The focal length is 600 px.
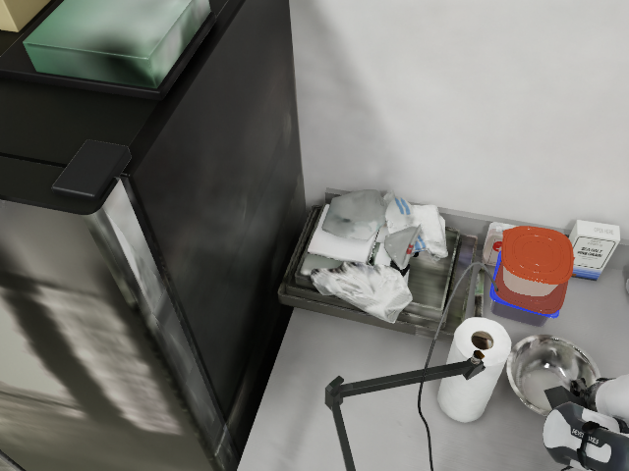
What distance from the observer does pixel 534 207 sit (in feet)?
4.929

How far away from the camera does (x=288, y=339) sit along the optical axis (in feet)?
4.851

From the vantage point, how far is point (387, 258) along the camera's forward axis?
146.0 centimetres

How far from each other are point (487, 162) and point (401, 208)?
236 mm

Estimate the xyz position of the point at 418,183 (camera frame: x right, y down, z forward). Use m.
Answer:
(0.268, -0.133, 1.550)

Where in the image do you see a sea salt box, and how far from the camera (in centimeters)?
(591, 251), 146.4 centimeters

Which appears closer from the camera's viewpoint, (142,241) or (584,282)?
(142,241)

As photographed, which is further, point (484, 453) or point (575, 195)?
point (575, 195)

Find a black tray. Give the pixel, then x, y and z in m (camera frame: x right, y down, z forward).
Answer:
(27, 72), at (-0.419, -0.239, 0.876)

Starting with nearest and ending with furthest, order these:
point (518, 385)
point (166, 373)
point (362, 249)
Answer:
point (166, 373) → point (518, 385) → point (362, 249)

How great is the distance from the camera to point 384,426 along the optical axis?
1330mm

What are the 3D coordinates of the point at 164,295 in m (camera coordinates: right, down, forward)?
(-0.229, 0.092, 0.918)

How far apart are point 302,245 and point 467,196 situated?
44.2 centimetres

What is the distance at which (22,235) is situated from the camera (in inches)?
30.53

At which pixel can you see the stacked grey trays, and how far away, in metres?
(405, 328), 1.404 metres

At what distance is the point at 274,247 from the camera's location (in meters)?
1.482

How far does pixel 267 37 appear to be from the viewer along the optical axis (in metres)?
1.153

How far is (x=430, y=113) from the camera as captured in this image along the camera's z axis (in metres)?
1.366

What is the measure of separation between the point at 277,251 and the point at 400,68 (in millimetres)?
537

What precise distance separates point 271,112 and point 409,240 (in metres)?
0.462
